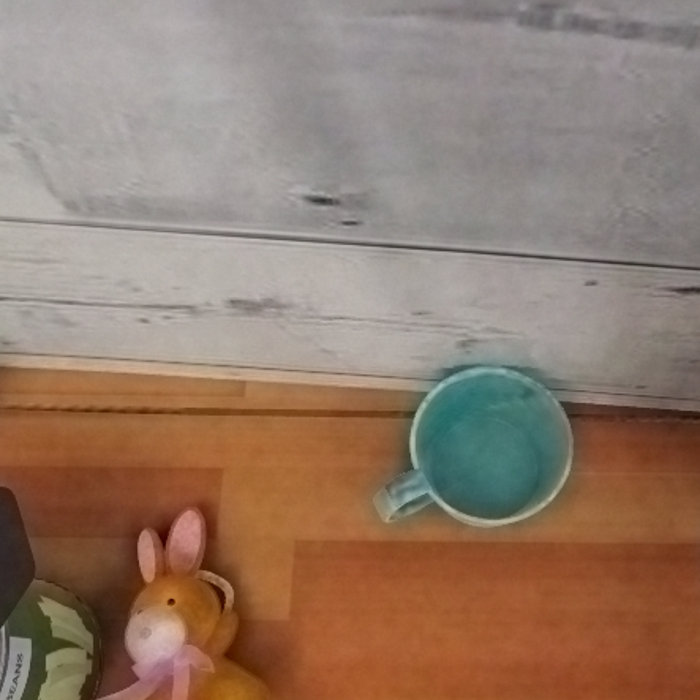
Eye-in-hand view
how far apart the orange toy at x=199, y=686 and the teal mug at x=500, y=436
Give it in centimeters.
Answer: 14.3 cm
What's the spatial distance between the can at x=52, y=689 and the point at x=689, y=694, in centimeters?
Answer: 22.0 cm
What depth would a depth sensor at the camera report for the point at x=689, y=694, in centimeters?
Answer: 28.2 cm
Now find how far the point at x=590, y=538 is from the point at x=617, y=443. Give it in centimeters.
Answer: 4.1 cm
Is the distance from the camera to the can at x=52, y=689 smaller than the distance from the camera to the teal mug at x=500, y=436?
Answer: yes
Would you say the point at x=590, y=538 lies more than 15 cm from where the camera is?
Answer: yes
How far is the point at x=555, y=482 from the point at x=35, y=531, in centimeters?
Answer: 20.2 cm
